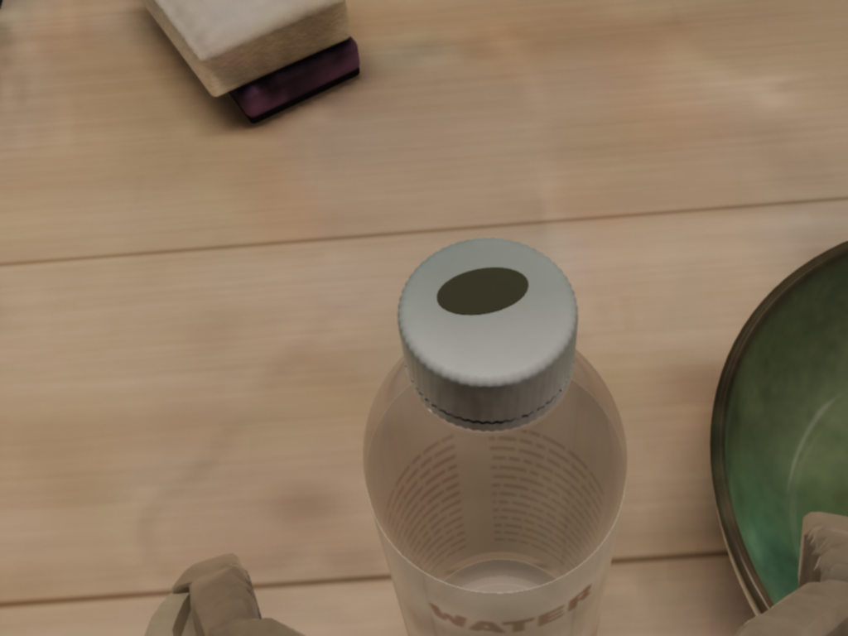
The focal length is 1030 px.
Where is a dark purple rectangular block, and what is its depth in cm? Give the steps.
Pixel: (320, 69)
Edge pixels: (240, 108), (358, 54)
Span in the image = sqrt((358 - 240)^2 + (108 - 54)^2) = 130 px
Physical span: about 6.3 cm
Depth = focal length * physical span / span in the image = 1030 * 6.3 / 130 = 49.9 cm
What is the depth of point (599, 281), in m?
0.433
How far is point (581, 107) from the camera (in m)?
0.490
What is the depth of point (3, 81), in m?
0.524
